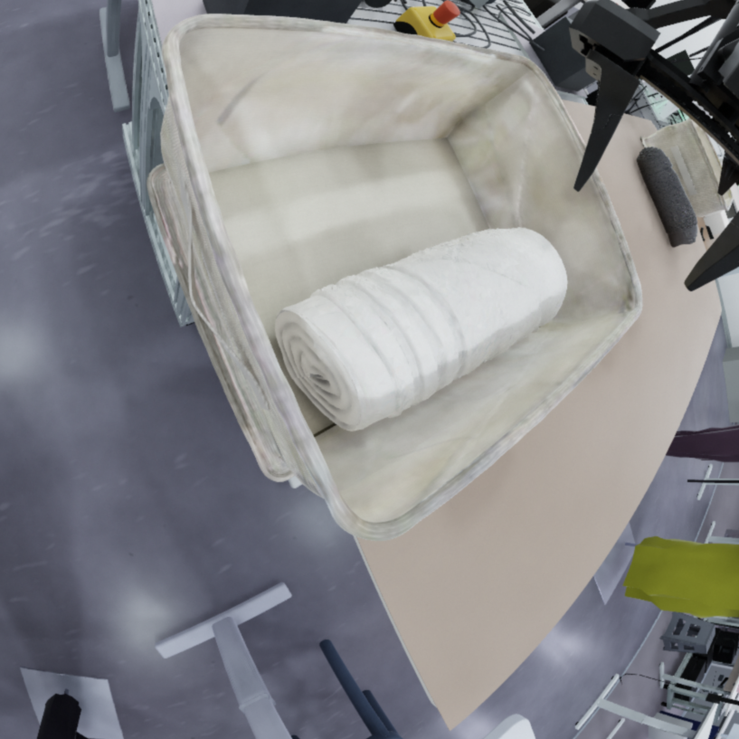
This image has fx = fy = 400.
the white rolled towel located at (355, 329) depth estimate = 19 centimetres
d(the surface at (364, 658), the dark gray rolled towel located at (674, 224)) = 160 centimetres
farther target (the dark gray rolled towel located at (674, 224), the surface at (371, 394)) = The dark gray rolled towel located at (674, 224)
the surface at (292, 518) range from camera = 115 centimetres
more remote of the surface at (667, 216) and the surface at (364, 658) = The surface at (364, 658)
